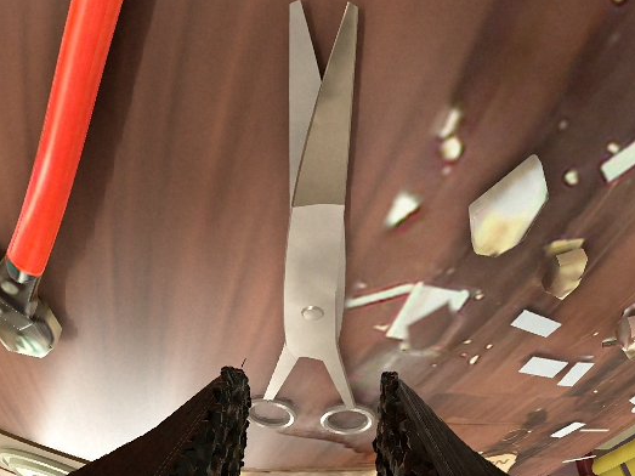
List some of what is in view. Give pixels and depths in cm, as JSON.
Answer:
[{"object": "red handled pliers", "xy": [60, 134], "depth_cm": 8.6}, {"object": "white offcut", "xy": [545, 327], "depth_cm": 14.5}, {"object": "armchair", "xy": [631, 454], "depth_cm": 63.7}, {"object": "silver steel scissors", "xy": [319, 197], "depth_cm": 11.0}]

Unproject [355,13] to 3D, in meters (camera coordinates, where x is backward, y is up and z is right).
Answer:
(-0.080, 0.043, 0.007)

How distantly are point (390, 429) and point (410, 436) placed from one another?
16 millimetres

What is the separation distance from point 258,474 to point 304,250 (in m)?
0.209

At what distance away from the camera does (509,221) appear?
0.110 meters

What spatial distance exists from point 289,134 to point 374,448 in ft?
0.241

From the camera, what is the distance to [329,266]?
126mm

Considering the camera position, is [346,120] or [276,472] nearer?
[346,120]

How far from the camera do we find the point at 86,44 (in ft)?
0.245

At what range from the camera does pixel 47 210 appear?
0.327 feet

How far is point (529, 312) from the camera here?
0.457 feet

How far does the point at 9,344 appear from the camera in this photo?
152 mm

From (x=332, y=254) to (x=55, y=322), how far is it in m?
0.117

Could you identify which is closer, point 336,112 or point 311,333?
point 336,112

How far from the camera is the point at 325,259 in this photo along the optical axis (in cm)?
12.4

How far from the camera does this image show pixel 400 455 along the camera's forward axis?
7.1 cm

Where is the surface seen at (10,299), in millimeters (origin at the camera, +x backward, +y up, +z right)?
(-129, -21, -105)

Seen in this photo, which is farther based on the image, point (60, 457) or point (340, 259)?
point (60, 457)
